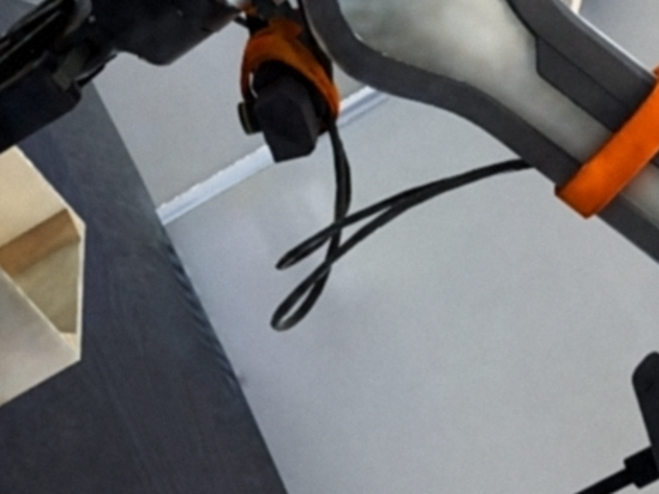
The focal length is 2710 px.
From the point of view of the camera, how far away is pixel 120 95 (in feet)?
9.28

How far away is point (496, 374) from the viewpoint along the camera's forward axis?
2670 millimetres

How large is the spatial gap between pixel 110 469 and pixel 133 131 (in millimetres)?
429

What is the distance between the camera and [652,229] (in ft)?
3.77

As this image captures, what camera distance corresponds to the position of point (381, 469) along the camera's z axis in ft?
8.88

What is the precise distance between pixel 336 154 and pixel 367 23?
153mm

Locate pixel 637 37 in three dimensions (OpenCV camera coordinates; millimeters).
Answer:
(298, -203, 2637)

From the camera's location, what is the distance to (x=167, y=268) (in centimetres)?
273.2

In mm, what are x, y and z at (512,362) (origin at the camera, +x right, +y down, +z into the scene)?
(180, 113, 2665)

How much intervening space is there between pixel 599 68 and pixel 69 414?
1479 mm

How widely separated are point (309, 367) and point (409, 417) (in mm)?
117

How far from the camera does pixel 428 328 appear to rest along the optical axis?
2.70 meters

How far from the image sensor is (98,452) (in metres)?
2.55

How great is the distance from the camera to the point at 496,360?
8.762 feet

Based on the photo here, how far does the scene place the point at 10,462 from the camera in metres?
2.55

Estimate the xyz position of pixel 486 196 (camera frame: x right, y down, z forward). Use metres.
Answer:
(0.155, -0.050, 2.682)
